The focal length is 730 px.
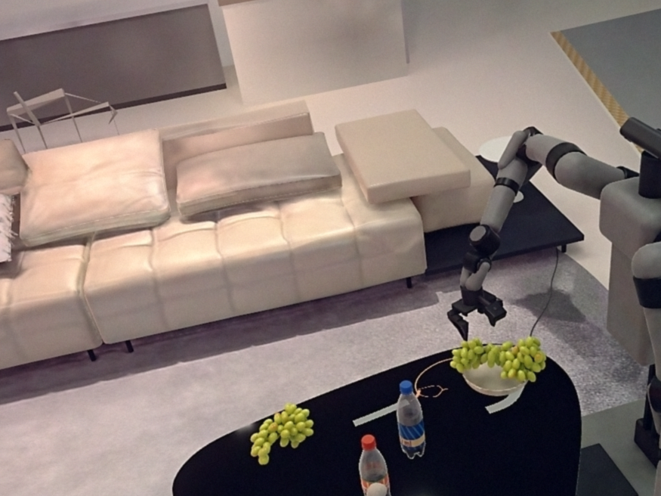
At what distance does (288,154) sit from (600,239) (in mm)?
1472

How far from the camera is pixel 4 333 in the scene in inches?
113.77

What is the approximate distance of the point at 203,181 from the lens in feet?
10.60

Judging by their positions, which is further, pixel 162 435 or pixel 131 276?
pixel 131 276

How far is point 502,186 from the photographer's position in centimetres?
185.1

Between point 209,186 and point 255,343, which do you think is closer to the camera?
point 255,343

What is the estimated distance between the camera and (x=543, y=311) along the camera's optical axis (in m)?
2.88

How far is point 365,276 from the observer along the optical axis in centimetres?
305.0

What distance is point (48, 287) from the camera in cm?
290.8

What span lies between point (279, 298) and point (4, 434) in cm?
114.2

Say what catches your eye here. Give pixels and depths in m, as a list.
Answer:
- cola bottle [415, 438]: 1.794 m
- cushion [123, 183]: 3.224 m
- green grapes [526, 366]: 1.965 m

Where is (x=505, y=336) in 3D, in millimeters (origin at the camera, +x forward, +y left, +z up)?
(2785, -678, -343)

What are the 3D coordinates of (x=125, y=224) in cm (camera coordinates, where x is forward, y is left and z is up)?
(323.1, 89.0, 9.9)

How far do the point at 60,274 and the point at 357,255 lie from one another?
47.29 inches

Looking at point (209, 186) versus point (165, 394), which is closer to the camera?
point (165, 394)

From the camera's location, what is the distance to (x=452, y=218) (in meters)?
3.24

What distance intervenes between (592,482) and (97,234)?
2305 mm

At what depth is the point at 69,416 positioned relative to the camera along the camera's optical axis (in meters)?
2.78
